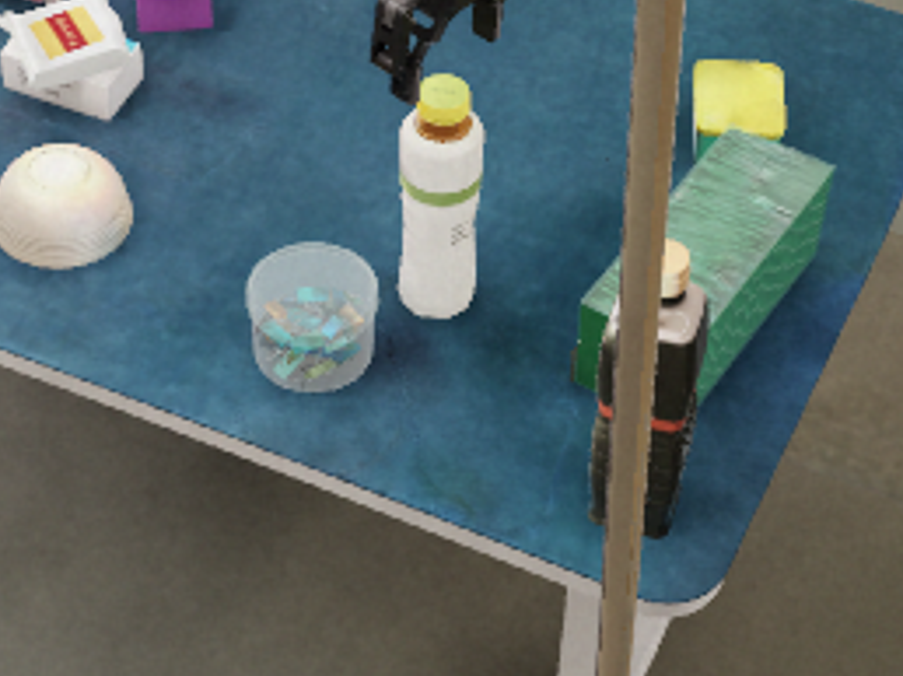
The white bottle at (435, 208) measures 0.06 m across.
